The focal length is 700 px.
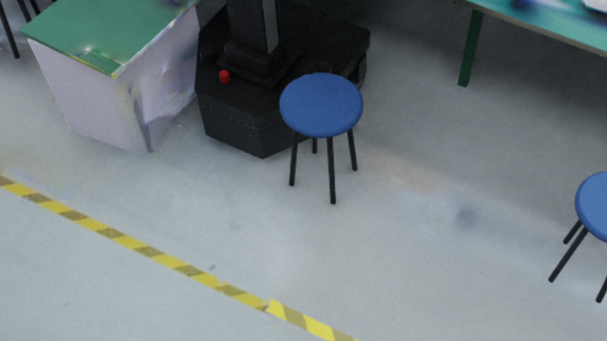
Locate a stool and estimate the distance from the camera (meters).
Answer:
(329, 117), 2.305 meters

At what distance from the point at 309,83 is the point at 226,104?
1.090 ft

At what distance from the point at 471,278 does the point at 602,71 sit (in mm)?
1248

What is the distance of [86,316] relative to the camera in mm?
2397

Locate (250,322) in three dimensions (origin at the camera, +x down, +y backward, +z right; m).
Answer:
(0.506, -2.352, -0.174)

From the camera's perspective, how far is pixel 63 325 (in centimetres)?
238.1

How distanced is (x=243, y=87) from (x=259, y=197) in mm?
407

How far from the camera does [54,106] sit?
9.673ft

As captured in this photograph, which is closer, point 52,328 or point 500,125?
point 52,328

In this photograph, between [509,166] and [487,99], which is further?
[487,99]

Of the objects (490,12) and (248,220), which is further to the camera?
(248,220)

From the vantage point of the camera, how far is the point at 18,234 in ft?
8.52

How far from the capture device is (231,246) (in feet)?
8.29

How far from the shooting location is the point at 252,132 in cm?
259.9

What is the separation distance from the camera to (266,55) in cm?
252.6

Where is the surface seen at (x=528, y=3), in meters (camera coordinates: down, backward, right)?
(-0.528, -2.139, 0.707)

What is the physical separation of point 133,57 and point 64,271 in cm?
76.5

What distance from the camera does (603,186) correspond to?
2100 millimetres
